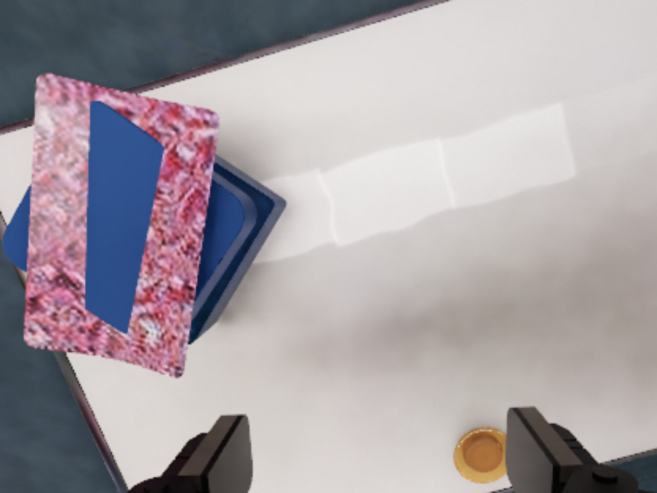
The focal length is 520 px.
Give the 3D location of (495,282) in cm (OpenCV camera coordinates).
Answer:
(7.7, 1.7, 23.4)

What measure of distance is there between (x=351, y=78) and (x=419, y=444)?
169 mm

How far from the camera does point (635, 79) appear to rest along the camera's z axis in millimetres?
224

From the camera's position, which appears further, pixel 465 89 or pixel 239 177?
pixel 465 89

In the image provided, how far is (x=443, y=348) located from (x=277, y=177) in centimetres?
10.7

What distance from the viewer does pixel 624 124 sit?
0.225 metres

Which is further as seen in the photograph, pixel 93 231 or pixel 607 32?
pixel 607 32

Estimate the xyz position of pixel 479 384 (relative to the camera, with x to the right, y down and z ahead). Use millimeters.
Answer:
(73, 67, 238)

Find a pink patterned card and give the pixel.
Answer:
(59,323)

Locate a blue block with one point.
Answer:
(127,168)

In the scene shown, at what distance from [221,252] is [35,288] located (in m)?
0.063

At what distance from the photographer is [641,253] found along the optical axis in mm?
228

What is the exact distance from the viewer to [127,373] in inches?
9.77

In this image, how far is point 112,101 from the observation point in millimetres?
180

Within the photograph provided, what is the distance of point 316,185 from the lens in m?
0.236

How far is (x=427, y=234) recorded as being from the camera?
23.4 centimetres

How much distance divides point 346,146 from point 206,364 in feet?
0.387

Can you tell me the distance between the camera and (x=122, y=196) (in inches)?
7.13
